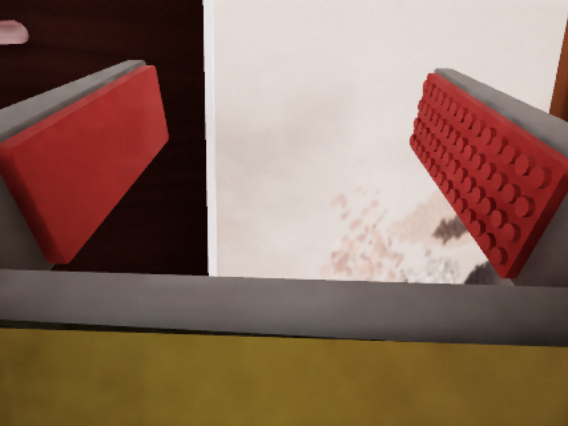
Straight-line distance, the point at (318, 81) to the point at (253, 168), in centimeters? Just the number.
4.1
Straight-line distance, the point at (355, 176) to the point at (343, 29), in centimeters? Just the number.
5.7
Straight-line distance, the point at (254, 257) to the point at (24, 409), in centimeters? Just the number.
11.2
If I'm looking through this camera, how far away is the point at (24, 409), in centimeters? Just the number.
1.7
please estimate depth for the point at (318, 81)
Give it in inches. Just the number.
4.9
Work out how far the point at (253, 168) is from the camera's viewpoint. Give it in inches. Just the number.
4.7
